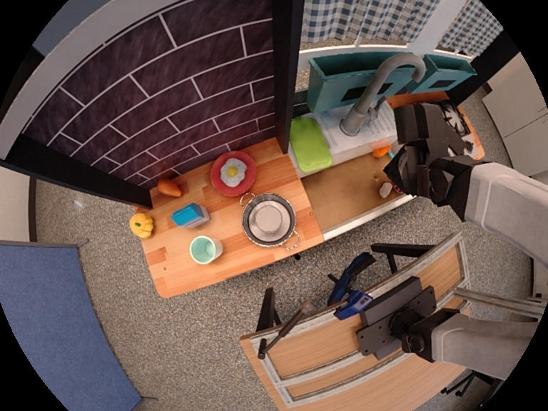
From the camera, how far is the red plate at (242, 155) (inches)? Format: JSON
=> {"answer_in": 16}
Report the depth value at the tap spout at (373, 85). Give it in inches. Format: JSON
=> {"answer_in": 10}
Using depth, how far is the tap spout at (373, 85) from the orange carrot at (164, 188) (inches)? Format: JSON
=> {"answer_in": 17}
Say how far the green tray at (309, 152) is from the spot at pixel (413, 43). Give it in inches. Format: JSON
=> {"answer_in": 13}
How far away does the spot at pixel (86, 325) sit from the point where this was shot (inches)? Format: JSON
=> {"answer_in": 27}
Please compute the straight-line distance between the silver metal pot at (272, 199) and the red plate at (242, 155). Give it in inches. Format: JSON
=> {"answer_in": 4}
